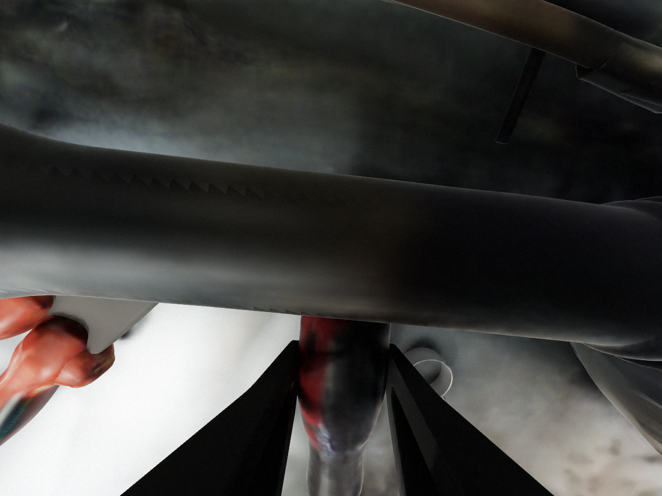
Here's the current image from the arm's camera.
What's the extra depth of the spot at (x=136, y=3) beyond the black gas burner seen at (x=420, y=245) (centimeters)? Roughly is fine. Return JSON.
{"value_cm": 5}

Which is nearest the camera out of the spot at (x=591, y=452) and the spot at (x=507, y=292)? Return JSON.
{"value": "spot at (x=507, y=292)"}

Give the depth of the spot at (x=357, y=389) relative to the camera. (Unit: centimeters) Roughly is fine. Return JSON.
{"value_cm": 9}

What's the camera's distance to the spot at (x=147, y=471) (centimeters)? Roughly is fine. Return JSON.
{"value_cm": 13}

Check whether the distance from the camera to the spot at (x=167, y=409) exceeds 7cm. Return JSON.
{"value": true}

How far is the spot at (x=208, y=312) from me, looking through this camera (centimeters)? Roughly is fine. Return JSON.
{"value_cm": 11}

